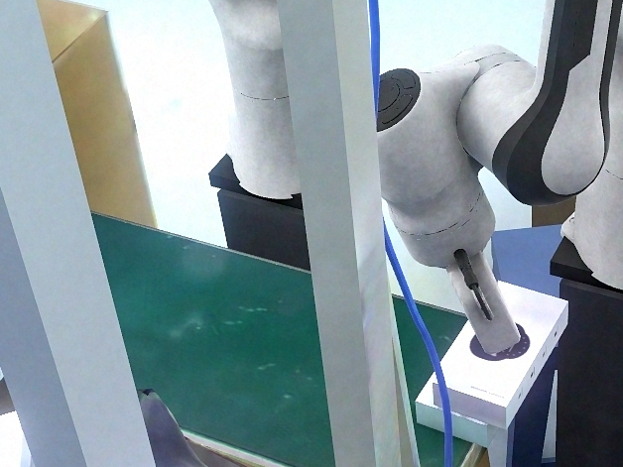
Given pixel (462, 259) and pixel (607, 209), return the one closer to the camera. pixel (462, 259)
Given the pale grey upright post @ (337, 236) and pixel (238, 183), return the one closer to the camera. pale grey upright post @ (337, 236)
Given pixel (326, 281) and pixel (83, 151), return the one closer to the camera. pixel (326, 281)
